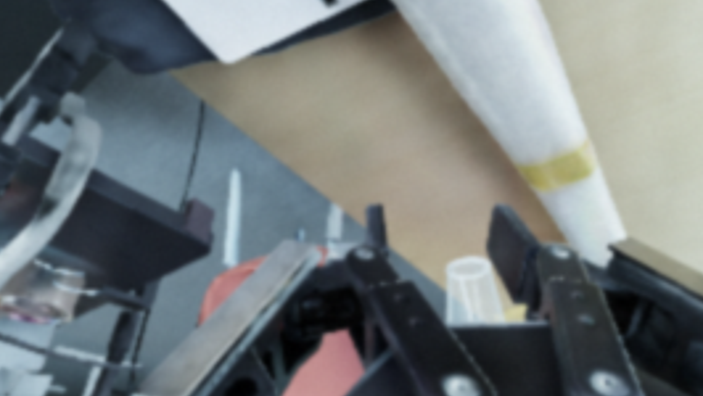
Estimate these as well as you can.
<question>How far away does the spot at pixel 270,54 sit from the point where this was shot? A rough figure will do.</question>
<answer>0.34 m</answer>
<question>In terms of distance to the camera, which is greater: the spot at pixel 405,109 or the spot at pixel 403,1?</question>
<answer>the spot at pixel 405,109</answer>
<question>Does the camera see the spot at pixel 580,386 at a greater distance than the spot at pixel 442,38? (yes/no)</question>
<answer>no</answer>
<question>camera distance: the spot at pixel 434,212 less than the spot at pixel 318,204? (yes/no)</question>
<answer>yes</answer>
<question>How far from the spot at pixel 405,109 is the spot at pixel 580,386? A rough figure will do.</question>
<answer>0.33 m</answer>
